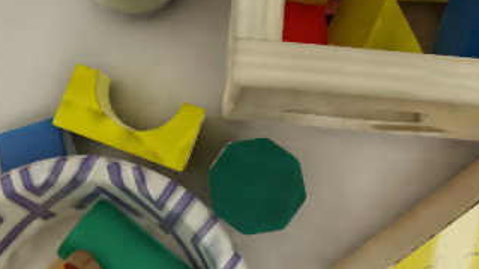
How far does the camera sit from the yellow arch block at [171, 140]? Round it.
21cm.
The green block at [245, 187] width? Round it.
4cm.
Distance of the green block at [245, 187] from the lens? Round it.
20cm.
